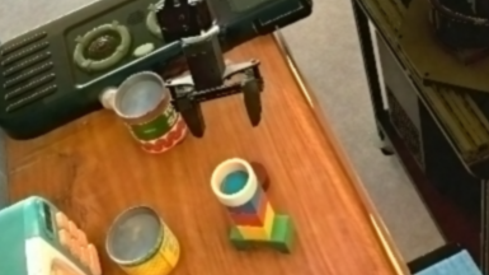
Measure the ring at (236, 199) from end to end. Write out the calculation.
Real span ≈ 4.5 cm
Endpoints: (223, 161), (244, 203)
Span in pixels = sqrt((244 - 223)^2 + (203 - 161)^2) = 47 px
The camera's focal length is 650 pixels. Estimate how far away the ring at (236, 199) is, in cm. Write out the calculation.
Distance = focal length * real span / span in pixels = 650 * 4.5 / 47 = 62.2 cm
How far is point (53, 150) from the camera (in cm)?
86.3
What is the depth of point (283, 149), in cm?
77.8
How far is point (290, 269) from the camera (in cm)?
67.9
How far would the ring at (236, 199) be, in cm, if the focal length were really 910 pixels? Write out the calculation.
Distance = focal length * real span / span in pixels = 910 * 4.5 / 47 = 87.1 cm
